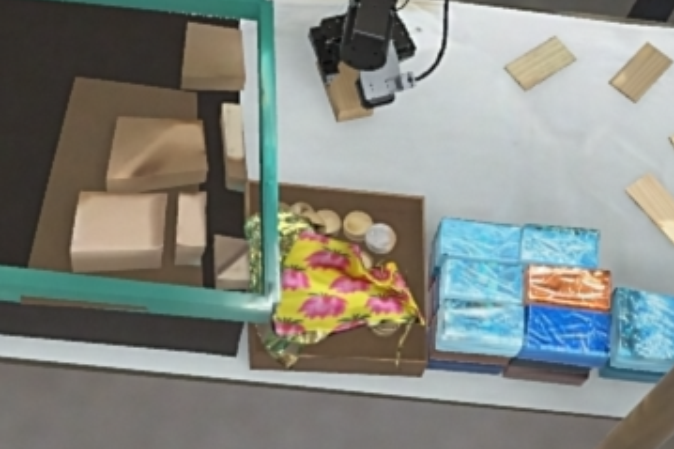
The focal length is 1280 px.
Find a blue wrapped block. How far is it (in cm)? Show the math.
Position in the image: (543, 325)
Opposite edges: (524, 330), (609, 341)
Span in the image = sqrt((609 - 524)^2 + (341 - 330)^2) = 86 px
True span: about 10.1 cm
Distance from the camera = focal length * true span / span in the image = 1280 * 10.1 / 86 = 150.3 cm
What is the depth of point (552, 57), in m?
1.818
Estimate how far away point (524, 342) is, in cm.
147.3
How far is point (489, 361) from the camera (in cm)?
152.0
